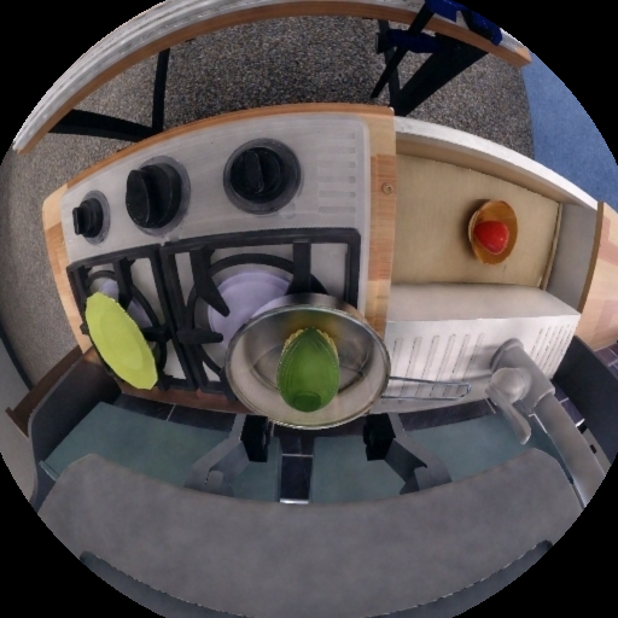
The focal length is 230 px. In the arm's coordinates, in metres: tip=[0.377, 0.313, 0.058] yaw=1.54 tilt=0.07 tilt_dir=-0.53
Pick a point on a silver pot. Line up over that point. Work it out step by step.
Silver pot: at (266, 340)
Spot straight below the gripper: (317, 409)
Gap right in the picture ≈ -0.034 m
Gap up in the picture ≈ 0.009 m
Picture right, in the arm's axes = (cos(yaw), sin(yaw)) = (cos(1.54), sin(1.54)) = (0.031, 1.000)
Picture up, in the arm's axes = (-sin(yaw), cos(yaw)) = (-1.000, 0.031)
Move = gap right × picture right + gap up × picture up = -0.034 × (0.031, 1.000) + 0.009 × (-1.000, 0.031) = (-0.010, -0.034) m
Target = tip + move = (0.377, 0.313) + (-0.010, -0.034) = (0.367, 0.279) m
Distance to move = √((-0.010)² + (-0.034)²) = 0.035 m
Lined up to begin with (within 0.02 m)? 0.035 ≥ 0.02, so no
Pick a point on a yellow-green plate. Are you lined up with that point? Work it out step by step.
Yellow-green plate: at (114, 326)
Spot straight below the gripper: (317, 409)
Gap right in the picture ≈ -0.171 m
Gap up in the picture ≈ 0.016 m
Picture right, in the arm's axes = (cos(yaw), sin(yaw)) = (cos(1.54), sin(1.54)) = (0.031, 1.000)
Picture up, in the arm's axes = (-sin(yaw), cos(yaw)) = (-1.000, 0.031)
Move = gap right × picture right + gap up × picture up = -0.171 × (0.031, 1.000) + 0.016 × (-1.000, 0.031) = (-0.021, -0.171) m
Target = tip + move = (0.377, 0.313) + (-0.021, -0.171) = (0.356, 0.142) m
Distance to move = √((-0.021)² + (-0.171)²) = 0.172 m
Lined up (within 0.02 m)? 0.172 ≥ 0.02, so no
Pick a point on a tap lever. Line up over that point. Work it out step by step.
Tap lever: at (505, 382)
Spot straight below the gripper: (317, 409)
Gap right in the picture ≈ 0.168 m
Gap up in the picture ≈ -0.028 m, ignoring height (the point only appears above the landing spot because of the viewpoint)
Picture right, in the arm's axes = (cos(yaw), sin(yaw)) = (cos(1.54), sin(1.54)) = (0.031, 1.000)
Picture up, in the arm's axes = (-sin(yaw), cos(yaw)) = (-1.000, 0.031)
Move = gap right × picture right + gap up × picture up = 0.168 × (0.031, 1.000) + (-0.028) × (-1.000, 0.031) = (0.033, 0.167) m
Target = tip + move = (0.377, 0.313) + (0.033, 0.167) = (0.410, 0.480) m
Distance to move = √(0.033² + 0.167²) = 0.170 m
Lined up to begin with (within 0.02 m)? 0.170 ≥ 0.02, so no
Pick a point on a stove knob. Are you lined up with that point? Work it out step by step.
Stove knob: at (162, 207)
Spot straight below the gripper: (317, 409)
Gap right in the picture ≈ -0.102 m
Gap up in the picture ≈ 0.101 m
Picture right, in the arm's axes = (cos(yaw), sin(yaw)) = (cos(1.54), sin(1.54)) = (0.031, 1.000)
Picture up, in the arm's axes = (-sin(yaw), cos(yaw)) = (-1.000, 0.031)
Move = gap right × picture right + gap up × picture up = -0.102 × (0.031, 1.000) + 0.101 × (-1.000, 0.031) = (-0.104, -0.099) m
Target = tip + move = (0.377, 0.313) + (-0.104, -0.099) = (0.273, 0.214) m
Distance to move = √((-0.104)² + (-0.099)²) = 0.144 m
Lined up (within 0.02 m)? 0.144 ≥ 0.02, so no
